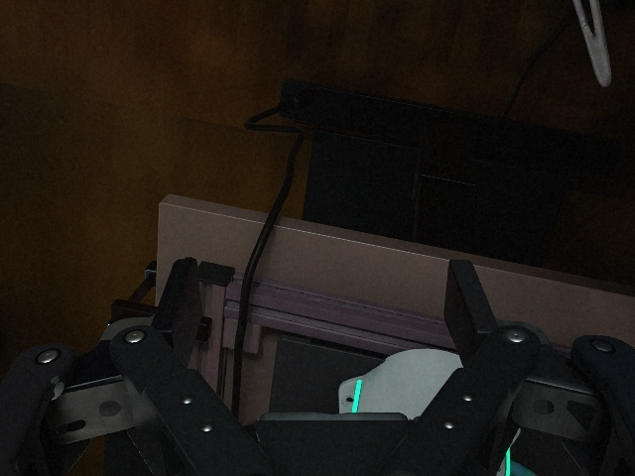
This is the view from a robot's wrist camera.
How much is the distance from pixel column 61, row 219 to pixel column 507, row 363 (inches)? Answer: About 62.1 in apart.
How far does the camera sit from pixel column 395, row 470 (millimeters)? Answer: Its depth is about 114 mm.
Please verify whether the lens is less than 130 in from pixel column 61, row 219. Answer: Yes.
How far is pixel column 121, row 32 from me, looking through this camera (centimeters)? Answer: 134.8 cm, roughly.
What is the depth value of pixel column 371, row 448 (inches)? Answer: About 5.0 in.
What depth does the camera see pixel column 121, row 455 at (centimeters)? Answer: Roughly 75.5 cm from the viewpoint.
